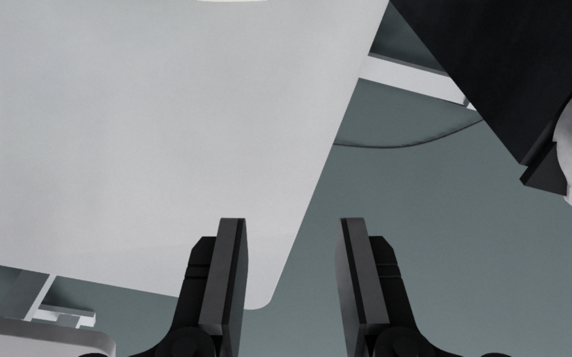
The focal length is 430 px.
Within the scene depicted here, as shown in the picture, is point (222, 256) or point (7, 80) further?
point (7, 80)

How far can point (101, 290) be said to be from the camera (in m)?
1.72

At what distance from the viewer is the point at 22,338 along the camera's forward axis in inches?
22.63

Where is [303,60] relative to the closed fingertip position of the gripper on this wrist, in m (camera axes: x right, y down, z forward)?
(0.012, -0.119, 0.230)

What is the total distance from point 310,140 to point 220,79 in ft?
0.32

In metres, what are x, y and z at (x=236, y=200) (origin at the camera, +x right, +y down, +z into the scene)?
(-0.051, 0.022, 0.439)

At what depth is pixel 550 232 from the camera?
5.041ft

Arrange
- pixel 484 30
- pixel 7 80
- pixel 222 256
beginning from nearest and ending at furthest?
pixel 222 256
pixel 7 80
pixel 484 30

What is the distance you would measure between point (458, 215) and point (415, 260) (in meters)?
0.24

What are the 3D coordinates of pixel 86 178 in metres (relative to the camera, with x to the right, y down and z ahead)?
(-0.195, 0.000, 0.424)

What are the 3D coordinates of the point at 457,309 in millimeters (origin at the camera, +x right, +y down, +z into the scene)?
(705, 540, 1785)

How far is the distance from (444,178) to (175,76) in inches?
47.44

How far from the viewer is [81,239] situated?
47.0 centimetres

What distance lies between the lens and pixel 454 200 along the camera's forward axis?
1455 millimetres

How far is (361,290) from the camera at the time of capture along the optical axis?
10.1cm

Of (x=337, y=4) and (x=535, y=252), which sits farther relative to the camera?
(x=535, y=252)

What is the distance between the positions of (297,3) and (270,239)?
0.25 m

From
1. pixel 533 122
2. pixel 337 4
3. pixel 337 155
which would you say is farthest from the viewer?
pixel 337 155

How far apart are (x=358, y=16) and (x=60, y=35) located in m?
0.23

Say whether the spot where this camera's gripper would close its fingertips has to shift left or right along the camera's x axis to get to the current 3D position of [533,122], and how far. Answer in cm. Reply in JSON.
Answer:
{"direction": "right", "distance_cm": 23.2}

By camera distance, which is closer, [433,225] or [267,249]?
[267,249]

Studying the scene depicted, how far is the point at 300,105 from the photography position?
37.8 cm

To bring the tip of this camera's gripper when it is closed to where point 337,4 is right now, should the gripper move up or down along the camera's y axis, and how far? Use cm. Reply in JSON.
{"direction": "up", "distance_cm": 15.4}

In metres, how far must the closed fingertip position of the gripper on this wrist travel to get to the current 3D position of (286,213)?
0.33

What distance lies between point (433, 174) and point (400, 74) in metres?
0.40

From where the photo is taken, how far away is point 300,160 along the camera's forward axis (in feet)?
1.35

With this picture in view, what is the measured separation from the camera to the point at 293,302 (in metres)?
1.76
